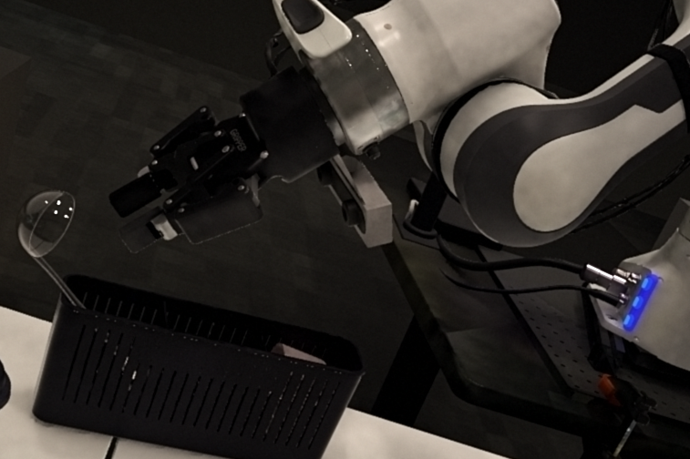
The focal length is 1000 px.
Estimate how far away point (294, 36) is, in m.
0.72
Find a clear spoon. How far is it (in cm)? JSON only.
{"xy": [58, 208], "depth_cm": 71.8}
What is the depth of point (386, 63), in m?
0.70
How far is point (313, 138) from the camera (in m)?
0.72
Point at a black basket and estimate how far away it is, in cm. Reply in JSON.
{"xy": [183, 398], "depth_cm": 82.2}
